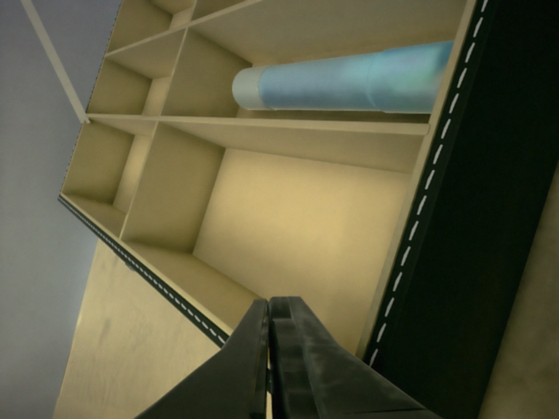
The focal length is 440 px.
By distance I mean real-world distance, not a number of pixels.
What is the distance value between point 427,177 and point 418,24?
0.082 meters

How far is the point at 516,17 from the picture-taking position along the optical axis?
94mm

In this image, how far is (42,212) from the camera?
0.417 meters

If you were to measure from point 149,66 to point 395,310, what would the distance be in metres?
0.301

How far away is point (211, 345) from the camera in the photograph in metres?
0.226

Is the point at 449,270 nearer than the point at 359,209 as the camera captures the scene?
Yes

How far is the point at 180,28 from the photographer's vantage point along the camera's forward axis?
23.1cm

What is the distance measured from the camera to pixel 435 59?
0.124 m

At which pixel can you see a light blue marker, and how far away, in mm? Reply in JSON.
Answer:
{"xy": [407, 68], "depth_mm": 132}

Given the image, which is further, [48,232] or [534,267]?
[48,232]

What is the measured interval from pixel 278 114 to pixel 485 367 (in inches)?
5.69

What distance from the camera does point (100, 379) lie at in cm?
32.4

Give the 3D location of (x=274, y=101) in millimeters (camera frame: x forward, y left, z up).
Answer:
(194, 2, 48)

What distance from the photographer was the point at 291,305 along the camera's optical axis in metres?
0.097

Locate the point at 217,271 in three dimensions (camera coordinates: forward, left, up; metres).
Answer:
(0.219, 0.031, -0.031)

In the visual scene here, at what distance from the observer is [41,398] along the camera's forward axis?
0.417 meters

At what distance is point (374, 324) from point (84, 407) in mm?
319

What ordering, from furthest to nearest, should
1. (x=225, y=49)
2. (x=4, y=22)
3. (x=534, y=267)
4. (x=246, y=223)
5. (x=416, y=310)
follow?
(x=4, y=22)
(x=225, y=49)
(x=246, y=223)
(x=534, y=267)
(x=416, y=310)
